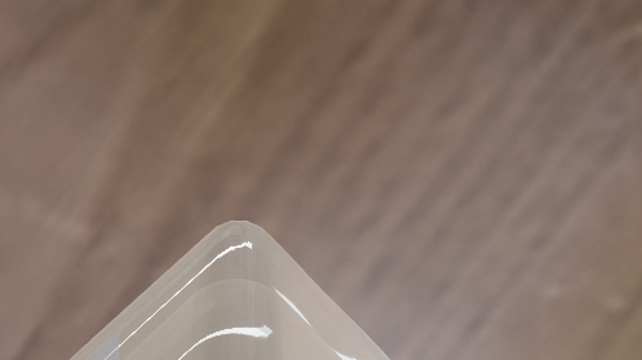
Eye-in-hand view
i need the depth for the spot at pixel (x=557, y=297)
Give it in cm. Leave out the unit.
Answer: 19.0
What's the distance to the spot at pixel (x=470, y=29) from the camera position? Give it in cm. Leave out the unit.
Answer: 18.5
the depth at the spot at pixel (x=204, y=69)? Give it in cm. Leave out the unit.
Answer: 18.4
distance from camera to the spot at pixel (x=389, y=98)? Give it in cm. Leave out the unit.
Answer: 18.6
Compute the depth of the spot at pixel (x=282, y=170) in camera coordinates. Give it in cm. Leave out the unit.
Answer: 18.6
